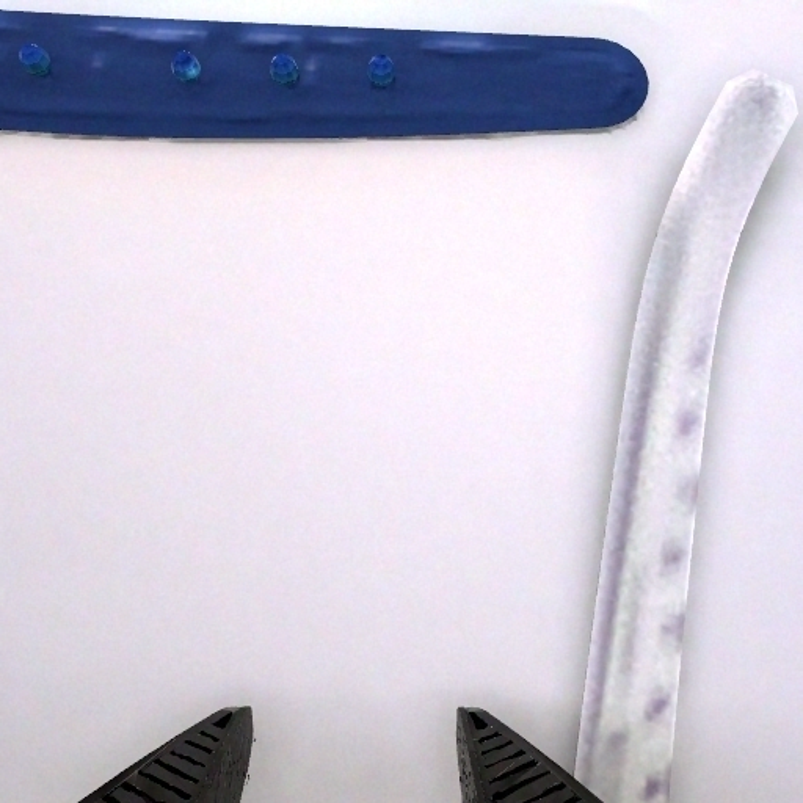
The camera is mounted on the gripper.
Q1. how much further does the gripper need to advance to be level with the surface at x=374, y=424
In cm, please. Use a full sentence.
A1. In the pointing direction, the distance still to close between the jaws and the surface at x=374, y=424 is 6.7cm.

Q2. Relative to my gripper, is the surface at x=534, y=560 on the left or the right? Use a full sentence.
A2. Relative to the gripper, the surface at x=534, y=560 is on the right.

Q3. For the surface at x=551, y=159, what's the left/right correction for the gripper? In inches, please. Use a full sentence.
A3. In the left-right direction, the surface at x=551, y=159 is displaced from the claw by 2.2in to the right.

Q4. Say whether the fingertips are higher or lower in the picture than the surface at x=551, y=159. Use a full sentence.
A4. The fingertips are lower in the picture.

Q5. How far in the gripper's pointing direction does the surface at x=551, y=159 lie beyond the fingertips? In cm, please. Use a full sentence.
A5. Looking down the gripper's axis, the fingertips are behind the surface at x=551, y=159 by 11.7cm.

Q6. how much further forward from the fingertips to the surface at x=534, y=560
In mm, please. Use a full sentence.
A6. In the gripper's forward direction, the gap from the tips to the surface at x=534, y=560 measures 44mm.

